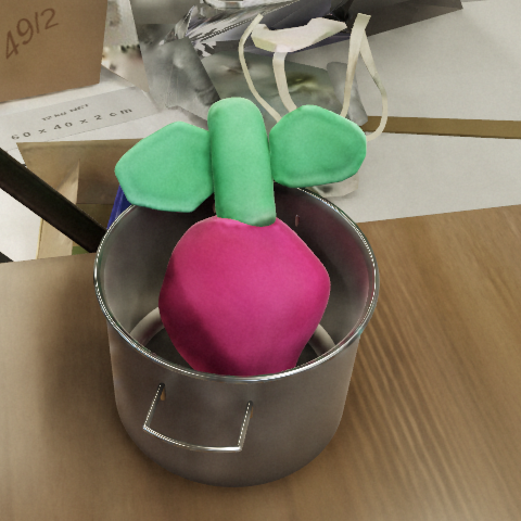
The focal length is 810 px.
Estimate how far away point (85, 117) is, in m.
1.642
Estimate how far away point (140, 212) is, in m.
0.293
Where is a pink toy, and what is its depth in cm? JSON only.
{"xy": [241, 305], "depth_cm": 27.1}
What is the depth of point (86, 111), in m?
1.658
